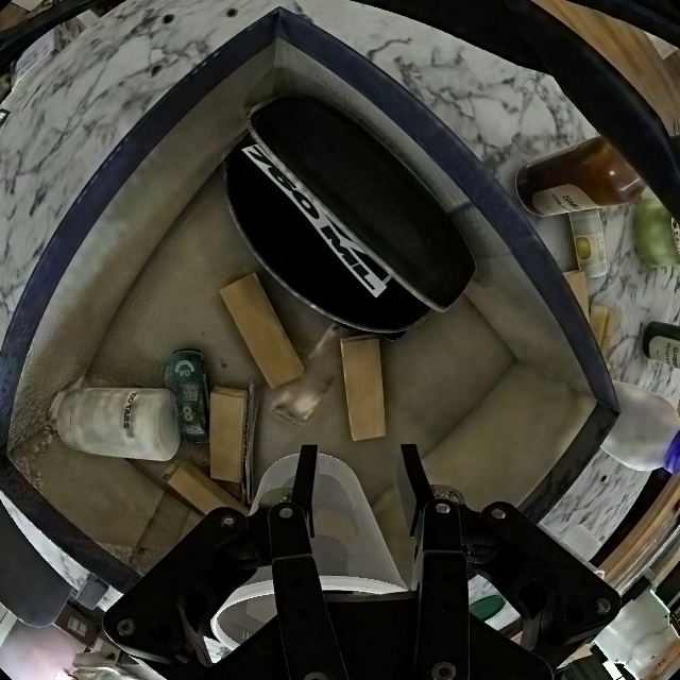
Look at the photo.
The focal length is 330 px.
**Does the wooden block at pixel [259, 326] lie on the left-hand or right-hand side of the gripper?
A) left B) right**
A

**Relative to the gripper, how far over to the left or right is the dark green cylinder at pixel [197, 428]?
A) left by 11.3 cm B) right by 11.3 cm**
A

**Find the depth of the dark green cylinder at pixel [197, 428].
A) 45.2 cm B) 93.6 cm C) 21.8 cm**
C

**The wooden block at pixel [259, 326] — how far ahead of the fingertips along the approach axis?
A) 8.4 cm B) 4.1 cm**
A

**Would you say the white pill bottle at pixel [97, 418] is less than 9 cm from the gripper's fingertips?
A) No B) Yes**
A

